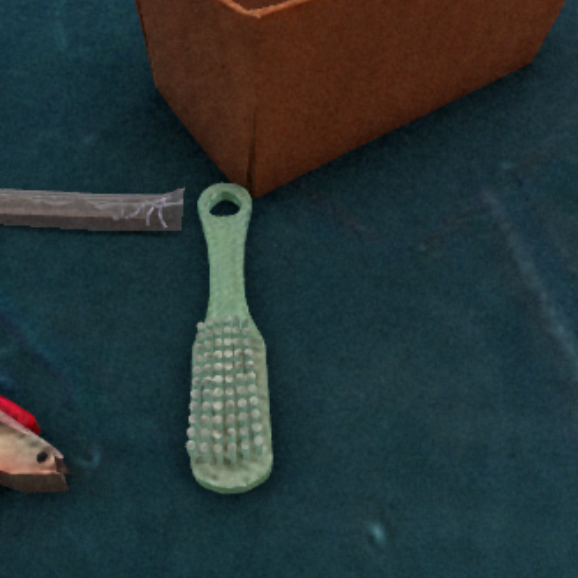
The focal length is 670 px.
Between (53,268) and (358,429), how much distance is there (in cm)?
17.3

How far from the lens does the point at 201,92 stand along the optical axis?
349mm

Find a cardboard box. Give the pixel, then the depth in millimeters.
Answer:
(256,57), 280 millimeters

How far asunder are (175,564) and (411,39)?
0.861 ft

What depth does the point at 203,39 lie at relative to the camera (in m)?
0.308

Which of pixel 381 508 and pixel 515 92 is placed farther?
pixel 515 92

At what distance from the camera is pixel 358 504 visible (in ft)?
0.950

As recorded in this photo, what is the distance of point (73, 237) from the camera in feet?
1.185

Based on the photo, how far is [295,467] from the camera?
0.297 metres

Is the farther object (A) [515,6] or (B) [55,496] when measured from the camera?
(A) [515,6]

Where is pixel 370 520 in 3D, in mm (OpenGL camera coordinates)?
(31, -86, -287)

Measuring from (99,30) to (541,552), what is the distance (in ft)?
1.367

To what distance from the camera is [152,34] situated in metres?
0.380

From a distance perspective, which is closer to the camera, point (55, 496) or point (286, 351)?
point (55, 496)

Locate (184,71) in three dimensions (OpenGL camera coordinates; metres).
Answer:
(-0.059, 0.123, -0.358)

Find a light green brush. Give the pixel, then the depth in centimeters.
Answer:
(229, 457), 28.3 centimeters

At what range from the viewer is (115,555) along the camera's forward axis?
277mm

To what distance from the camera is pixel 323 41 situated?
0.297 m

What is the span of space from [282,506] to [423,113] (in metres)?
0.248
